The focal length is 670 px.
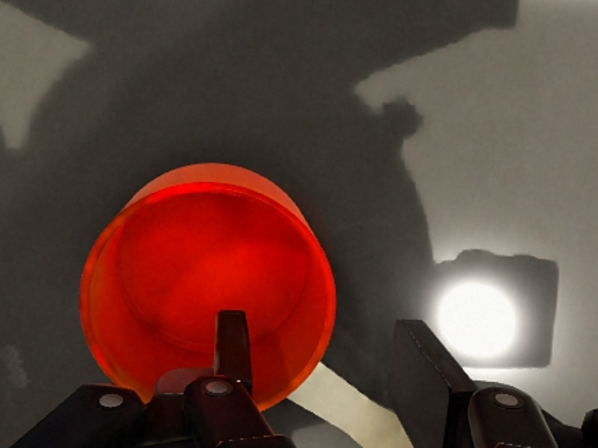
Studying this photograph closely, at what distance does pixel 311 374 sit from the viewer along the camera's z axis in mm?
164

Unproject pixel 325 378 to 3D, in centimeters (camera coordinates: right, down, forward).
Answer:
(0.5, 3.7, 16.6)

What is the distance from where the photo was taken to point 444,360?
0.147 metres

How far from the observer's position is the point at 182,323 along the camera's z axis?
18.9 cm

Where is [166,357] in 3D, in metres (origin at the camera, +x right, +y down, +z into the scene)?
(-0.037, 0.036, 0.181)

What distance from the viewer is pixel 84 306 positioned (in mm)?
151

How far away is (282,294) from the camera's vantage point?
0.620 ft

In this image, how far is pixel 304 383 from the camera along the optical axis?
16.5cm

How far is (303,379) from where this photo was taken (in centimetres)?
16.2

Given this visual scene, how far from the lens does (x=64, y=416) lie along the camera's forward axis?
0.345 ft

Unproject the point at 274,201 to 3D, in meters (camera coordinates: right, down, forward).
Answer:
(-0.006, -0.005, 0.149)

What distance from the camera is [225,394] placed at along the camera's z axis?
0.387ft
